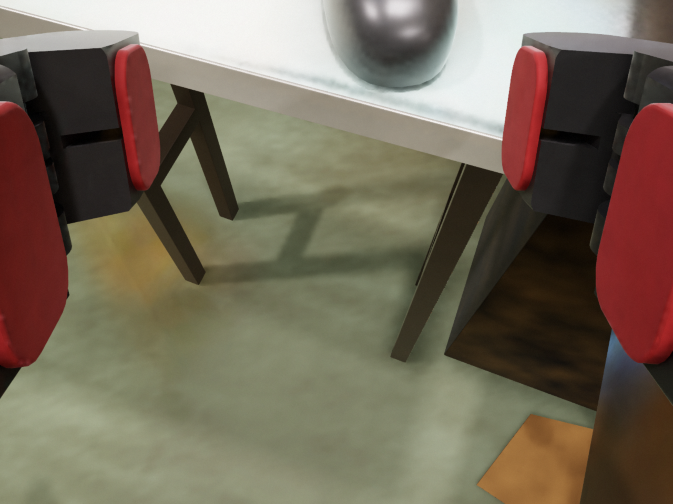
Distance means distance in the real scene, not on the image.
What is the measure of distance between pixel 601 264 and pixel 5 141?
0.092m

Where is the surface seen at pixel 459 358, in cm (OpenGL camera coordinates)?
(25.7, -22.2, -116.0)

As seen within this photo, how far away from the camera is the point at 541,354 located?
97.6 cm

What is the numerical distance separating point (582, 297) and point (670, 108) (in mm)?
740

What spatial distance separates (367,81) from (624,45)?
0.130m

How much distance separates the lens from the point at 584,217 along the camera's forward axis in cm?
13.1

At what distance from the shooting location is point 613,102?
11.9 centimetres

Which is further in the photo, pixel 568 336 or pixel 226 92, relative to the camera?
pixel 568 336

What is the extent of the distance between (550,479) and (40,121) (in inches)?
46.23

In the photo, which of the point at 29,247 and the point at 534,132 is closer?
the point at 29,247

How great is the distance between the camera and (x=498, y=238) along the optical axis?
3.146 feet

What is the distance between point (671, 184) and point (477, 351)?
41.75 inches

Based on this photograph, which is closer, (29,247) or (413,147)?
(29,247)

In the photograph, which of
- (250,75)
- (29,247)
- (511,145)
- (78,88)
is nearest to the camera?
(29,247)

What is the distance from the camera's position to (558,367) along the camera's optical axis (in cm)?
100.0

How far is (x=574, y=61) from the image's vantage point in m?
0.120

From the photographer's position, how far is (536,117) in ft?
0.426

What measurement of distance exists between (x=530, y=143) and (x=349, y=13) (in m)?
0.128

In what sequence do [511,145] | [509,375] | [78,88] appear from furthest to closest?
[509,375]
[511,145]
[78,88]

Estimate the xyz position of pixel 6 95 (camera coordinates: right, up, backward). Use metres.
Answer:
(-0.048, 0.023, -0.080)

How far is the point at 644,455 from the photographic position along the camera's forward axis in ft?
1.104

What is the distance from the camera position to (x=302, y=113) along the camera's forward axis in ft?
0.825

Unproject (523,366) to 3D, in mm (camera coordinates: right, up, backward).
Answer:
(357, -218, -1061)
